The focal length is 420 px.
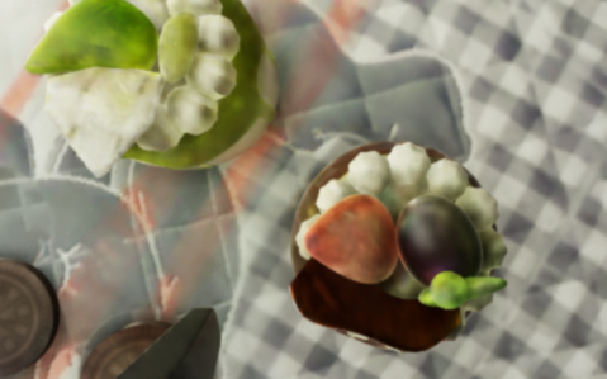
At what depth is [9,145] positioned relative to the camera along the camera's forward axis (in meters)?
0.190

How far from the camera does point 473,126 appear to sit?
0.161m

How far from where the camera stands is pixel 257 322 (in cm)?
17.4

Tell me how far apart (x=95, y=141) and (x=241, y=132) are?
4.3 cm

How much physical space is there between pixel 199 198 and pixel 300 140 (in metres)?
0.046

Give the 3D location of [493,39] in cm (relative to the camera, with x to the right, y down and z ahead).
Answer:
(7.7, -6.1, 15.9)

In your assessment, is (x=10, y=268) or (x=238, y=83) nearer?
(x=238, y=83)

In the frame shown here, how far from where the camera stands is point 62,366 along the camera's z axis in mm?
186

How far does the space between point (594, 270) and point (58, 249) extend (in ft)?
0.698

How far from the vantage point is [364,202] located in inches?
4.35

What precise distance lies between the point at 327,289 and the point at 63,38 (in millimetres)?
99

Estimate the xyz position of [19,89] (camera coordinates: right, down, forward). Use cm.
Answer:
(-11.2, -4.1, 18.9)

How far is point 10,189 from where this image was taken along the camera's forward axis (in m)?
0.190

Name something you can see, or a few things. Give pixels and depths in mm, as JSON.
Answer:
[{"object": "chocolate strawberry cake", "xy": [360, 257], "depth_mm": 103}, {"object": "green cake", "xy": [113, 75], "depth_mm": 126}]

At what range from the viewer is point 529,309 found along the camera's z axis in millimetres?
159

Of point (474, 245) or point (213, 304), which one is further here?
point (213, 304)

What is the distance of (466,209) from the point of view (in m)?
0.111

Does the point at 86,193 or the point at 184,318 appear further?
the point at 86,193
